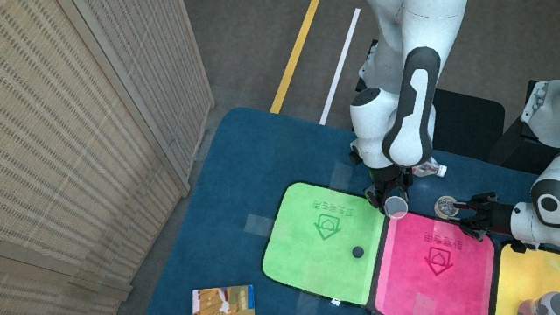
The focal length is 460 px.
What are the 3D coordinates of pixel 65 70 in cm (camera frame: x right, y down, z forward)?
(-50.2, -20.3, 106.9)

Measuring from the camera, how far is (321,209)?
1.27 meters

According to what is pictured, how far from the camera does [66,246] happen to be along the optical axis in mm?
1316

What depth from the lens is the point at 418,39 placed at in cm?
82.1

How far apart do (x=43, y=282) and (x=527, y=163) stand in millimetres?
1472

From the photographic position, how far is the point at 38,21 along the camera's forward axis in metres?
0.95

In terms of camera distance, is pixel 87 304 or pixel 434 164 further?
pixel 87 304

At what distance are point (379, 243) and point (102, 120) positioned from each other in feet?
2.73

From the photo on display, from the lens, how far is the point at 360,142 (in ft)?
3.46

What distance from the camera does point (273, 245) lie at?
4.034 feet

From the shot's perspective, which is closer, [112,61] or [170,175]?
[112,61]

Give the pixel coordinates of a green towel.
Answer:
[320,251]

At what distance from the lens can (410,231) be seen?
1232 mm

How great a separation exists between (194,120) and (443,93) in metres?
1.12

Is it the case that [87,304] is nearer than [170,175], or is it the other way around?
[87,304]

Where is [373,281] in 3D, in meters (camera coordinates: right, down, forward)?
(0.240, 0.319, 1.178)

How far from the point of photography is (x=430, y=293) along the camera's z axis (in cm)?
116.2

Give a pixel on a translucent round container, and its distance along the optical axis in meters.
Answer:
(444, 202), 1.238 meters

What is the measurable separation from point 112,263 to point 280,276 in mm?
761
